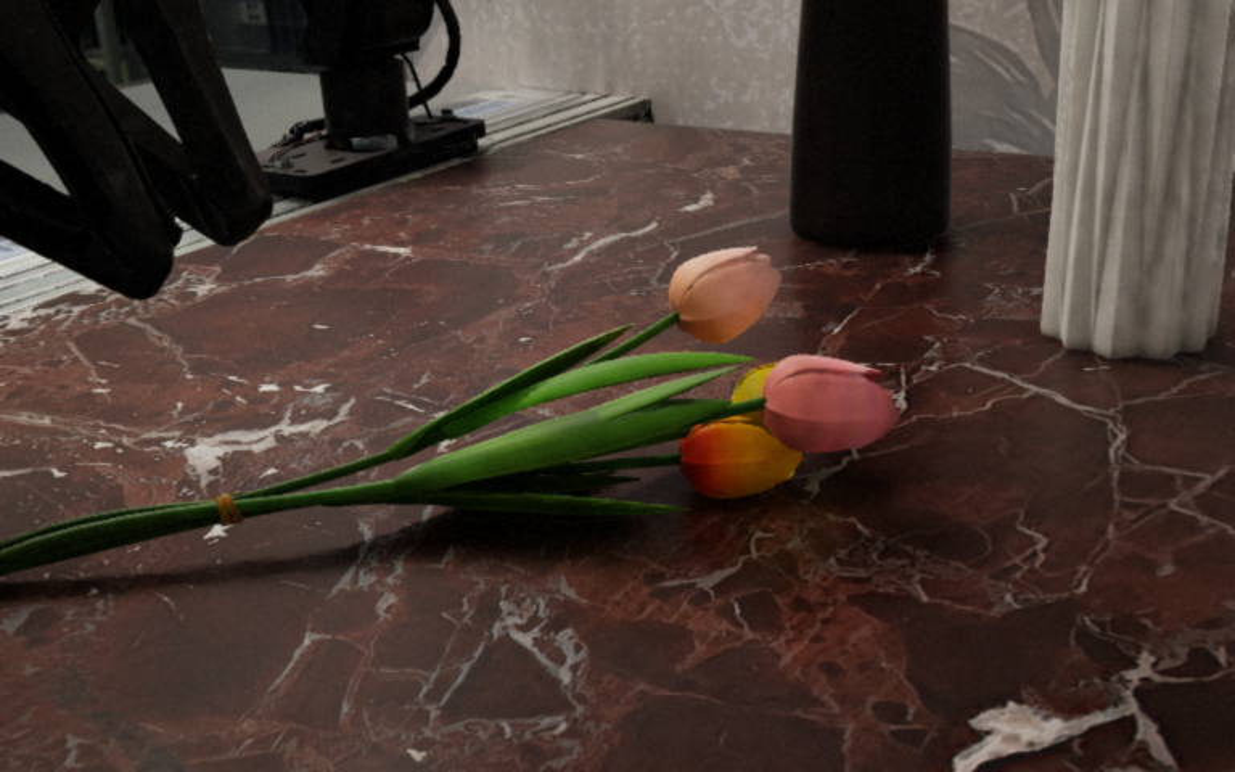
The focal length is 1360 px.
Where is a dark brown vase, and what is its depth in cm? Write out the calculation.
Location: (854, 68)
Endpoints: (793, 124), (951, 124)
Span in the image = 951 - 793 = 158 px
Actual span ≈ 9.1 cm
Distance from the camera = focal length · actual span / span in the image = 1360 · 9.1 / 158 = 78.3 cm
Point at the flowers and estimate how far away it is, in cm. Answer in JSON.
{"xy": [838, 418], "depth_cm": 46.6}
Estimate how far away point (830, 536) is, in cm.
48.2
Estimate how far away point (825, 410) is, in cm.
46.5
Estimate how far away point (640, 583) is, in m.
0.459
